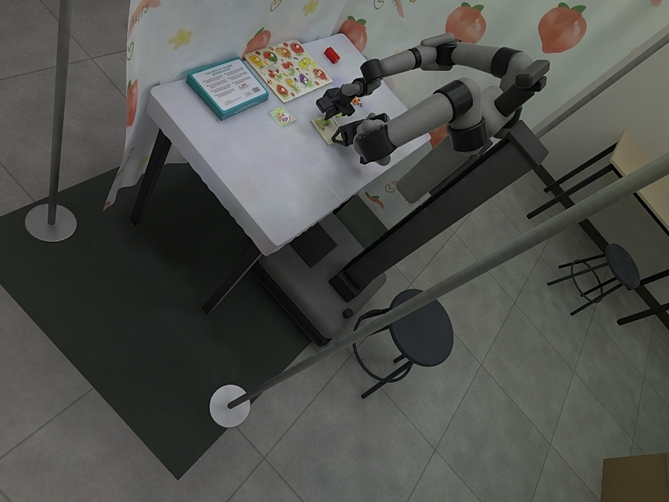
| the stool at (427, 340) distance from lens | 1.79 m |
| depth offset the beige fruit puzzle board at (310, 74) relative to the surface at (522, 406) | -0.86 m |
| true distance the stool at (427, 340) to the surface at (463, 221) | 1.43 m |
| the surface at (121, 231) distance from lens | 1.86 m |
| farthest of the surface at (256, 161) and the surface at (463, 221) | The surface at (463, 221) |
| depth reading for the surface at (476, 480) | 2.18 m |
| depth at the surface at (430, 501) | 2.01 m |
